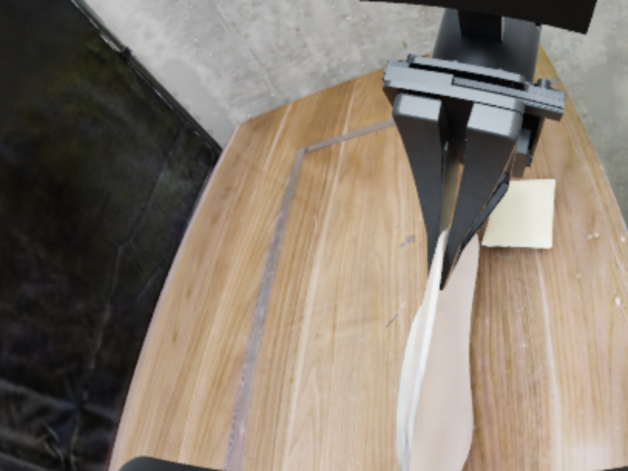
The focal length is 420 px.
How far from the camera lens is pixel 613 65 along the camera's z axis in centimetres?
68.8

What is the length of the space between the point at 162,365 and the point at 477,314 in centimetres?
47.8

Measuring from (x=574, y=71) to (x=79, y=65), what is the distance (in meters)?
1.026

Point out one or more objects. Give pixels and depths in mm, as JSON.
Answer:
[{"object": "white plate", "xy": [422, 400], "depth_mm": 225}, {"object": "pale yellow sponge", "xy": [519, 220], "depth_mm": 425}]

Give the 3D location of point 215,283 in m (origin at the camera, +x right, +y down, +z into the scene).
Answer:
(-0.162, 0.076, 0.665)

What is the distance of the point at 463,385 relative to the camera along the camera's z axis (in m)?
0.325

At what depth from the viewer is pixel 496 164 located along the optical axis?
0.167m

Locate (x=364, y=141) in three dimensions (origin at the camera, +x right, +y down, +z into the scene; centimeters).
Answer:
(8.5, -16.2, 69.8)

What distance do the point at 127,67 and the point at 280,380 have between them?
2.450ft

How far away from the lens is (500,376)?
0.348 m

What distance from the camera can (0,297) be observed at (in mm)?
478

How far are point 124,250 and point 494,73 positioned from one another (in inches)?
28.08

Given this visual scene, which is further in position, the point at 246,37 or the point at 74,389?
the point at 246,37

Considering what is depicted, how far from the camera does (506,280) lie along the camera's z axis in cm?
40.7

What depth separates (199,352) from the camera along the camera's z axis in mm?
583

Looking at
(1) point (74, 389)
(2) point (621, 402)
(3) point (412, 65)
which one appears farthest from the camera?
(1) point (74, 389)

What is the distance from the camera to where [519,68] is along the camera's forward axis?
0.174 m

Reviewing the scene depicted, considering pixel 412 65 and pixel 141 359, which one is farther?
pixel 141 359
